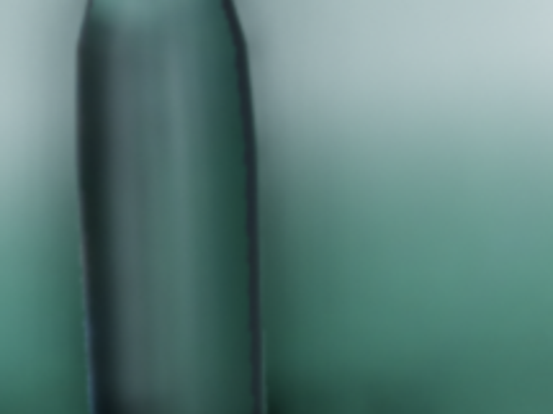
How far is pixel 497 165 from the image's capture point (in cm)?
12.8

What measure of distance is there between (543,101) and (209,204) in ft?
0.100

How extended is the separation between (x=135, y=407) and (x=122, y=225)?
1.4 centimetres

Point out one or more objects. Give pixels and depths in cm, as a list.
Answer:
- dark screwdriver (191, 109): 11.3 cm

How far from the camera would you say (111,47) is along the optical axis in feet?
0.371

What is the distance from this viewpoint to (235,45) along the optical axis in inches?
4.54

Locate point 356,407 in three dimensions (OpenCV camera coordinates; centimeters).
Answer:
(0.7, 1.7, 13.1)

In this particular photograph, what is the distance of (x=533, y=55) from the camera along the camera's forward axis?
0.126 meters

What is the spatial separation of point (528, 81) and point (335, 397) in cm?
3.1

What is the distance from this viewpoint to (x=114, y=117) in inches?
4.47

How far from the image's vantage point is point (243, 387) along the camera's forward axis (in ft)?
0.389

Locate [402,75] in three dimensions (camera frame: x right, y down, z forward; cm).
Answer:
(1.0, -1.0, 12.6)

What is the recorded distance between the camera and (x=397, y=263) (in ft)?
0.424

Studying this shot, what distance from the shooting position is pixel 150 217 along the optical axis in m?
0.114
